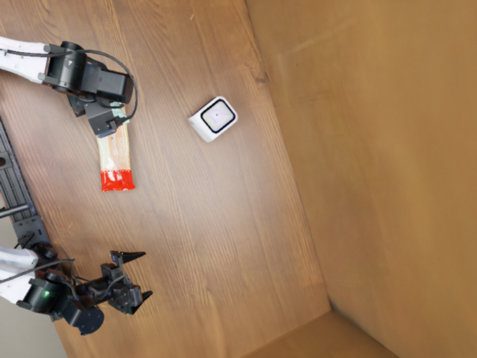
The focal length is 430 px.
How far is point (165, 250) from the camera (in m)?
1.279
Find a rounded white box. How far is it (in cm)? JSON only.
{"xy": [210, 123], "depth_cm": 123.3}
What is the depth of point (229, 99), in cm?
129.9
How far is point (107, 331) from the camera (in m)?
1.247
